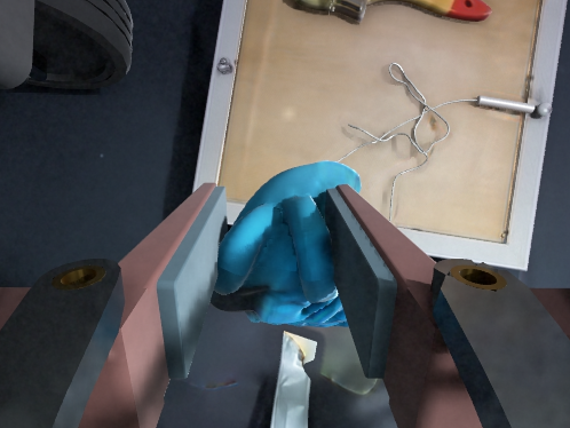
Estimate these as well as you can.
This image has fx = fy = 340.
Between the spot at pixel [211, 193] and the white cable near [520, 107], the nearer to the camera turns out to be the spot at pixel [211, 193].
The camera is separated from the spot at pixel [366, 209] by 0.082m.
Measured in 3D, the distance from the white cable near [520, 107] to the spot at pixel [366, 45] is 0.142m.
